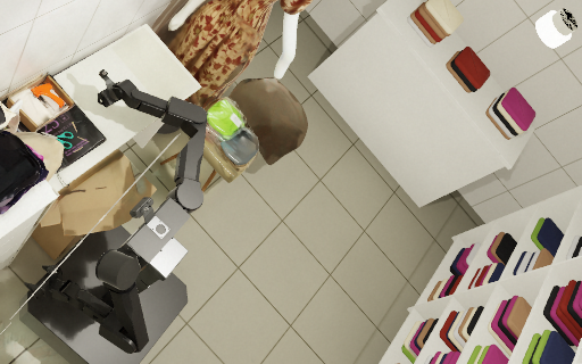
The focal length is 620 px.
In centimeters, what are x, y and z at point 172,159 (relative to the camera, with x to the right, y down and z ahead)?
(-69.0, -12.9, 359.6)

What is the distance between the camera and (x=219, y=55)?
9.782 ft

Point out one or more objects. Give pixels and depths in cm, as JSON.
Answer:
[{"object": "brown chair", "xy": [280, 125], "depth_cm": 346.1}, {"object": "orange tagging gun", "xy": [38, 91], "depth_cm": 252.7}, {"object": "brown cardboard box", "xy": [27, 123], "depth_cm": 248.2}]

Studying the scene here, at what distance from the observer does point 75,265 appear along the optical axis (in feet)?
9.664

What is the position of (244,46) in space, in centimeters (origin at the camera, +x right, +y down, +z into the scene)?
(-22.0, -64.9, 296.0)

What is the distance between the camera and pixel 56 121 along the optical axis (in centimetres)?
258.4

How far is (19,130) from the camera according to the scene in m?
2.490

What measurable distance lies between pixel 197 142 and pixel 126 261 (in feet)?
1.981

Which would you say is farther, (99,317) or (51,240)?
(51,240)

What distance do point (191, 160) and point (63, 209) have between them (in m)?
0.589

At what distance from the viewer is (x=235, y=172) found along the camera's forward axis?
328.8cm

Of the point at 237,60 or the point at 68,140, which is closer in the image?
the point at 68,140

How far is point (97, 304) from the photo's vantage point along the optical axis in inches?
96.41

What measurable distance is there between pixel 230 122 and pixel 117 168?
71.2cm

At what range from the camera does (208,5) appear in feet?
9.504

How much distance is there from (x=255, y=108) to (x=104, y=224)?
44.83 inches

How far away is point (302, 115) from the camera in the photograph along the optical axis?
3.457 m

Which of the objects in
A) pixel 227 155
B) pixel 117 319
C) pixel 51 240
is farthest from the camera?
pixel 227 155
